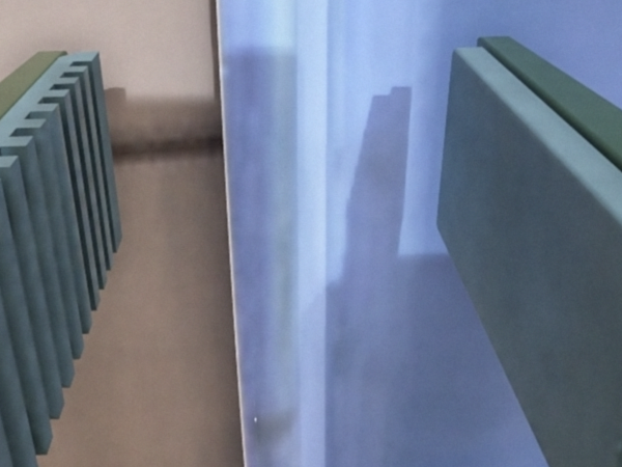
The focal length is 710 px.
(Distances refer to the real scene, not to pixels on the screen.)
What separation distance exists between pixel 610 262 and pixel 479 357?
0.110 m

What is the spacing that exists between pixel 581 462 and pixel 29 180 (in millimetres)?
45

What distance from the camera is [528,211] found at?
59 mm

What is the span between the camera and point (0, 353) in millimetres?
47

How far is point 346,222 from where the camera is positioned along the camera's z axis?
0.126 m

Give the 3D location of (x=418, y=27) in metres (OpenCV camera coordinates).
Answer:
(0.017, -0.033, 0.113)

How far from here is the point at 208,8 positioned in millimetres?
104

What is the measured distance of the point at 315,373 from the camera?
0.120 m

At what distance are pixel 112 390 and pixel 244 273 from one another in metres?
0.058

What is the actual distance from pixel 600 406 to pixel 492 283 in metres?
0.022

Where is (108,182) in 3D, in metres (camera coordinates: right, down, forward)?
(-0.024, -0.006, 0.081)

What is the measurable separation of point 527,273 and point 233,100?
35mm

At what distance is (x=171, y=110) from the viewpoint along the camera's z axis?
109 mm

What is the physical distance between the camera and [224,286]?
128mm

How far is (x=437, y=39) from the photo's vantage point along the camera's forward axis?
11.5 centimetres

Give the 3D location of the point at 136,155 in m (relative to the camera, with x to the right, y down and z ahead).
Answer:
(-0.028, -0.013, 0.111)

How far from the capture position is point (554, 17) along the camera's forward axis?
12.0 centimetres
